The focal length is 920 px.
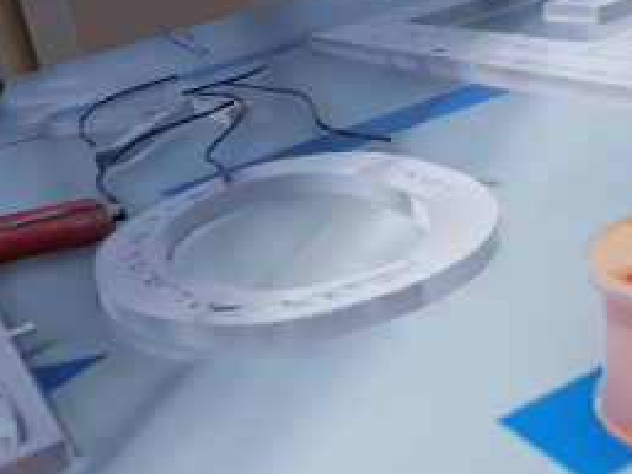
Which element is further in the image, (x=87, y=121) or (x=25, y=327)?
(x=87, y=121)

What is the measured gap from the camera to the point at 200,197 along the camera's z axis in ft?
1.220

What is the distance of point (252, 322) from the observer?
26.2 cm

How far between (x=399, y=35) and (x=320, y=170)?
22.9 centimetres

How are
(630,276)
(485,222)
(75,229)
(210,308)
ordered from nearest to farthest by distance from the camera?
(630,276)
(210,308)
(485,222)
(75,229)

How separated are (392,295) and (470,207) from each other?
2.39 inches

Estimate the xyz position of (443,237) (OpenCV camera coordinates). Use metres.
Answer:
(0.040, 0.000, 0.292)

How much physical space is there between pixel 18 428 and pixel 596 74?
0.296m

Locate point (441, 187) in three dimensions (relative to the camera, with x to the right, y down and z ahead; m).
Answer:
(0.045, -0.017, 0.331)

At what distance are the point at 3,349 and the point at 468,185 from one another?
166 mm

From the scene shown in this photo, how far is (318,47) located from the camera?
62.5cm

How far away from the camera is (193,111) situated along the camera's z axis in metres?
0.542

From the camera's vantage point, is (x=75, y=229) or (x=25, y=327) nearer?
(x=25, y=327)

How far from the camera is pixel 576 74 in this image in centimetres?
42.1

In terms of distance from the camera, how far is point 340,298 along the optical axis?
26.6cm

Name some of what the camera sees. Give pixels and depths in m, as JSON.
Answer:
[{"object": "red utility knife", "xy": [55, 222], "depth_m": 0.368}]

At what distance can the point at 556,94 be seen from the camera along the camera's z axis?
431 millimetres

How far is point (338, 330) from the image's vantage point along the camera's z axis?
26.2 cm
